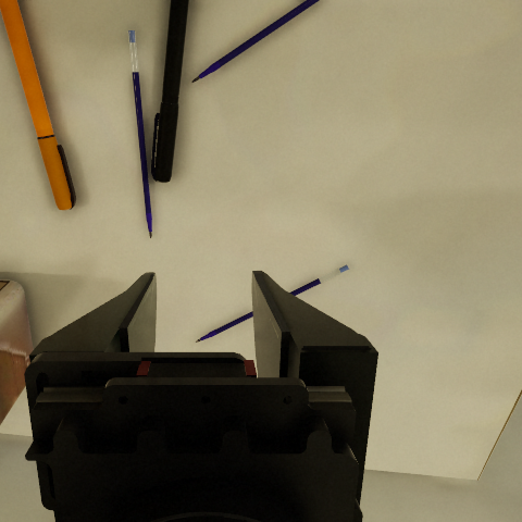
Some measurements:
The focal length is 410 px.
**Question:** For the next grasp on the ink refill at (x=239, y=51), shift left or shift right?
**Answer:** Right.

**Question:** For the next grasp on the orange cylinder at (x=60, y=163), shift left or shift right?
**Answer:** Left.

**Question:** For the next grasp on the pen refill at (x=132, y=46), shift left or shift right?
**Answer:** Left.

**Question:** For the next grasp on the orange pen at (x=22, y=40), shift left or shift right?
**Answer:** Left.

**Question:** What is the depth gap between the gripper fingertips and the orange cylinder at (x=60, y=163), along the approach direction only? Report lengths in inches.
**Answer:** 3.9 in.

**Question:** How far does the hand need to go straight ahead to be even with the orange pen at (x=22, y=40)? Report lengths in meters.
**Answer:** 0.087 m.

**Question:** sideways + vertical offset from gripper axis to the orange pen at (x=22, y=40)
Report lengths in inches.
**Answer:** 4.3 in left and 5.0 in up.

